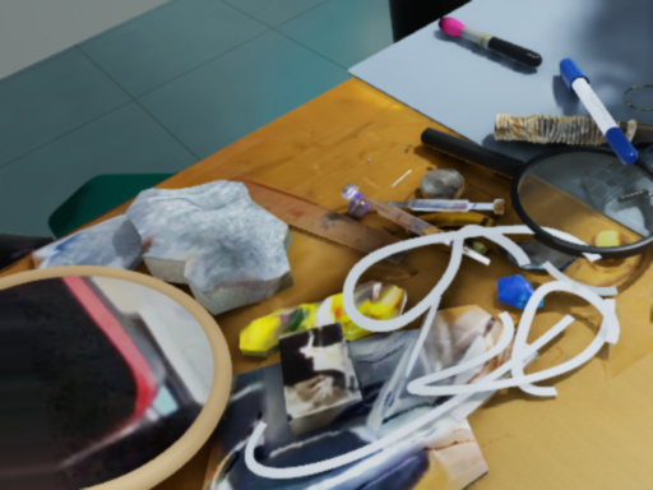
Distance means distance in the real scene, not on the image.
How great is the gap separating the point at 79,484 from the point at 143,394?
0.176ft

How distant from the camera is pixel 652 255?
35.2cm

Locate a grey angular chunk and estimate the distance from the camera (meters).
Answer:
[194,221], 0.405 meters

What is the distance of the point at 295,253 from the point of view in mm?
403

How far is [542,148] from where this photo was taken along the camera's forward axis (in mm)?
426

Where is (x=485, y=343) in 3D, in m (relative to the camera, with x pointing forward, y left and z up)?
(0.326, -0.079, -0.049)

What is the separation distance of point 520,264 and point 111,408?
22.2 centimetres

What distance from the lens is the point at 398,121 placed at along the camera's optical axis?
1.569 ft

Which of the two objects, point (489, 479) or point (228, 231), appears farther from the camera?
point (228, 231)

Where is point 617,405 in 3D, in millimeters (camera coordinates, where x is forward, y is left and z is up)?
(297, -132, -73)

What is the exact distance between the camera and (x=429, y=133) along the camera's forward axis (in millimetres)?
442

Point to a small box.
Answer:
(316, 374)

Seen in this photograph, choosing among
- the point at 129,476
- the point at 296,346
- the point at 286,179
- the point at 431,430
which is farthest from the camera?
the point at 286,179

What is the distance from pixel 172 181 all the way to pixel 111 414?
0.212m

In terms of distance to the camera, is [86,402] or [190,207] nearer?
[86,402]

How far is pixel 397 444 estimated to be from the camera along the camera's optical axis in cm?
29.8

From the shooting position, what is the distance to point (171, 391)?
323mm

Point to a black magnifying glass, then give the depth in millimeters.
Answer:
(547, 188), 379 millimeters

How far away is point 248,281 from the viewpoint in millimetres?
368

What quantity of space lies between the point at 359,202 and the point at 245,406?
14.8 centimetres
